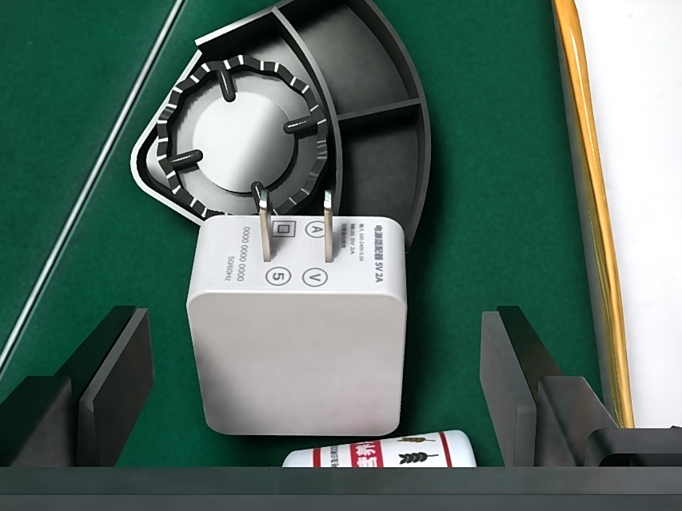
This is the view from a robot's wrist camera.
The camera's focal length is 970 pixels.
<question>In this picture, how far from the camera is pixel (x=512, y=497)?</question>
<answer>approx. 9.2 centimeters</answer>
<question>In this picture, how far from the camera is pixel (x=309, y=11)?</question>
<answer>approx. 23.5 centimeters</answer>
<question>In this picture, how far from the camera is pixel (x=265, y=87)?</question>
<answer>approx. 22.8 centimeters</answer>
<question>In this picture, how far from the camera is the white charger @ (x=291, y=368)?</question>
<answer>approx. 21.2 centimeters</answer>
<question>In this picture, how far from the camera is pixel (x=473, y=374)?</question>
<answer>approx. 24.7 centimeters</answer>
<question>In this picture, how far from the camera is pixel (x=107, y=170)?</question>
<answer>approx. 25.1 centimeters</answer>
